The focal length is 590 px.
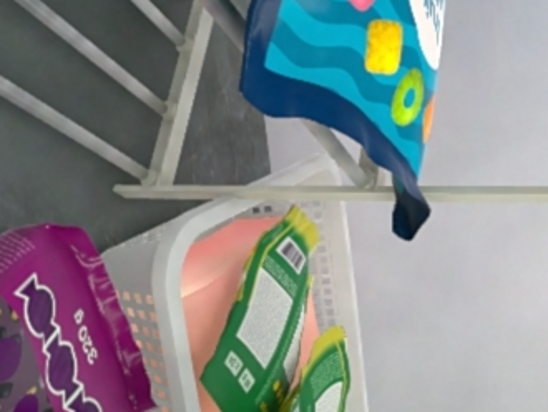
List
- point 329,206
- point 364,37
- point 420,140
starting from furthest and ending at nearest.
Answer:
point 329,206
point 420,140
point 364,37

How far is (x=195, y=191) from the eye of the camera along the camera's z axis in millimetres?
400

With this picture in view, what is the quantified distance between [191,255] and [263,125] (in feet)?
0.657

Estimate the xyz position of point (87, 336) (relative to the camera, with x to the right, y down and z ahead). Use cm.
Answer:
(-10.0, 7.0, 32.6)

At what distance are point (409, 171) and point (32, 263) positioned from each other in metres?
0.190

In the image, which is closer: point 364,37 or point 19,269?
point 364,37

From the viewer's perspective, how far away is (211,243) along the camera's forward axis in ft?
1.677

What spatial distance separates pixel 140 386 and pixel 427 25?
0.256 meters

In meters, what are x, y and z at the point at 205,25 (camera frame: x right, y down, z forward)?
(-0.052, -0.139, 0.461)

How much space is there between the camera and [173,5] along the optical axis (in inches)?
19.32

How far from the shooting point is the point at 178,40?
44.6 centimetres

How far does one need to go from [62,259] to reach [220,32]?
30.6 centimetres

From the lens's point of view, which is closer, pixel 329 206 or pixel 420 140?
pixel 420 140

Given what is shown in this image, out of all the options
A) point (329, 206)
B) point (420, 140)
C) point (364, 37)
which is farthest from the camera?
point (329, 206)

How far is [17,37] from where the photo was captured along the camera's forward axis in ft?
1.187

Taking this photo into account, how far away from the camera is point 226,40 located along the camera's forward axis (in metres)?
0.562

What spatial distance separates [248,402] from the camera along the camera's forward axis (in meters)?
0.417

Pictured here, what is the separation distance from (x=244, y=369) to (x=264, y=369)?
0.024 m

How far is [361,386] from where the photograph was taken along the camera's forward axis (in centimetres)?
60.1

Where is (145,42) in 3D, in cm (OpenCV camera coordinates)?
(-9.7, -12.5, 46.1)

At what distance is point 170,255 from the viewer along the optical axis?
33.9cm

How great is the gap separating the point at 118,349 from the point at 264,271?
12.5 centimetres
